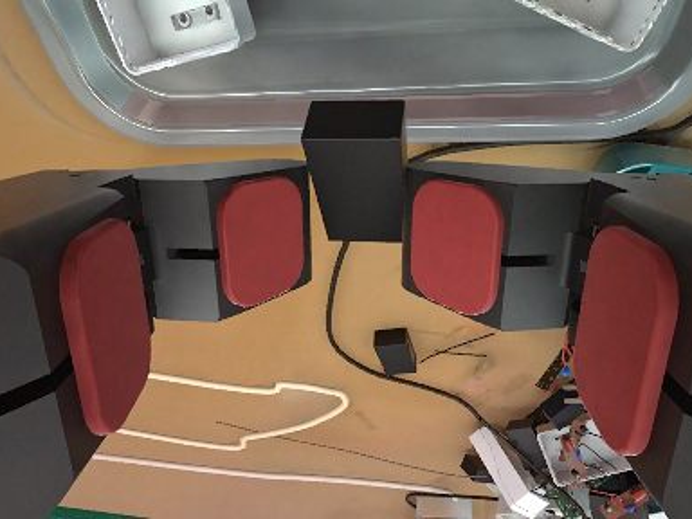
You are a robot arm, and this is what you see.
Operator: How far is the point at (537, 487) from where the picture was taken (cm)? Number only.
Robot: 46.7
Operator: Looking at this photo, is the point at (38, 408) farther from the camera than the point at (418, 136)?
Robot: no
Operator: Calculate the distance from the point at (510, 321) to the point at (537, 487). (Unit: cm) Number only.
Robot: 42.9
